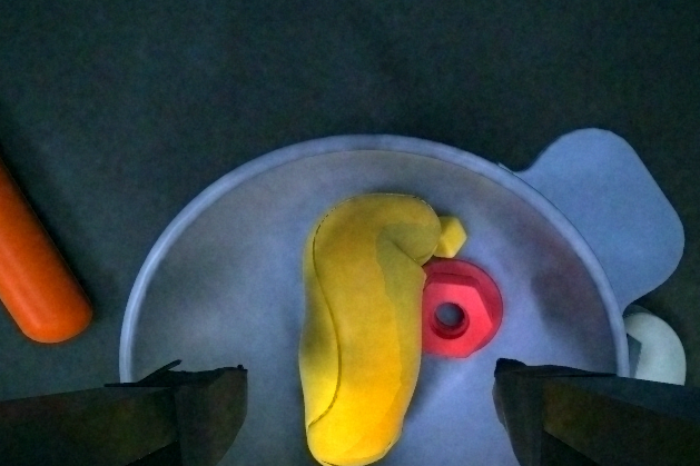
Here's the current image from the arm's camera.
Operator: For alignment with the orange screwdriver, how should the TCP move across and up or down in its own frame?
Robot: left 4.3 in, then up 0.4 in
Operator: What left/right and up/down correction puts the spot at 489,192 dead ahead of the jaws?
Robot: right 1.2 in, then up 1.7 in
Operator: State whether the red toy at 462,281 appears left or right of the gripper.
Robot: right
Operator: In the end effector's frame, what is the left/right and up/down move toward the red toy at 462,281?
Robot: right 1.1 in, then up 0.6 in
